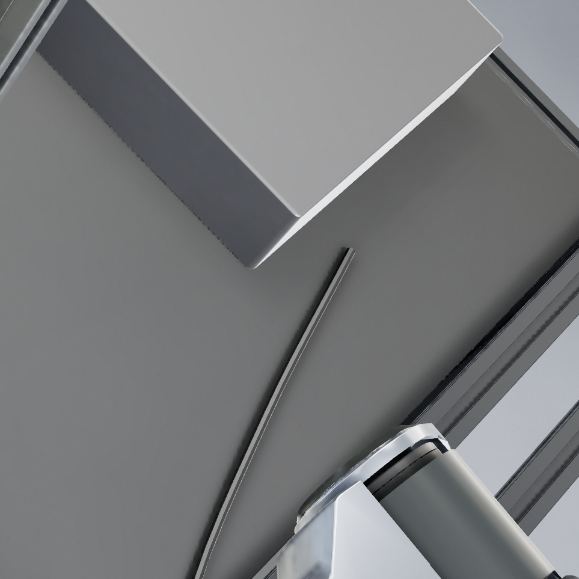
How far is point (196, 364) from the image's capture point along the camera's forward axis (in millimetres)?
1383

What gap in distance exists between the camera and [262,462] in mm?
1370

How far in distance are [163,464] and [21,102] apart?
0.843ft

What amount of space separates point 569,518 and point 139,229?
1.091m

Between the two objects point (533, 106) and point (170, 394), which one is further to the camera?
point (533, 106)

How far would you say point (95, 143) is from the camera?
143.1cm

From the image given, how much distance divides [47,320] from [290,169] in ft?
0.599

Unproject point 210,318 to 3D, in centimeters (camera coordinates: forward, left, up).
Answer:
(140.6, 5.0, -1.8)

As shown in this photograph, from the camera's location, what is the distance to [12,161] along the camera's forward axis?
4.574ft

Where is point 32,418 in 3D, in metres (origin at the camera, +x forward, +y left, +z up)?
(1.310, 0.151, -0.076)

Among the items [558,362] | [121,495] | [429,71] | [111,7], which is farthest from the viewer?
[558,362]

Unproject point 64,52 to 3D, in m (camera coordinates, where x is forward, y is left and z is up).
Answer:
(1.430, 0.144, 0.152)

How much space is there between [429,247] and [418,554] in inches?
29.18

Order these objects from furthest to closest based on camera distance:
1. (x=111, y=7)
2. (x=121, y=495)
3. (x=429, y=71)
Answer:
(x=429, y=71) > (x=111, y=7) > (x=121, y=495)

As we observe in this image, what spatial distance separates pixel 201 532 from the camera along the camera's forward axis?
1.325m

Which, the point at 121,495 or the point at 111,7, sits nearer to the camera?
the point at 121,495

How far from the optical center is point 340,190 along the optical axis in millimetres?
1475

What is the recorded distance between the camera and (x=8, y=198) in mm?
1379

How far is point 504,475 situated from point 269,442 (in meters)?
1.031

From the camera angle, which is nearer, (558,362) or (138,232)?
(138,232)

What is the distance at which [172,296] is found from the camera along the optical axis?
4.594 ft

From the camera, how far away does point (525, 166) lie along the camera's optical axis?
1603 mm

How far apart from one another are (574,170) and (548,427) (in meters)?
0.852
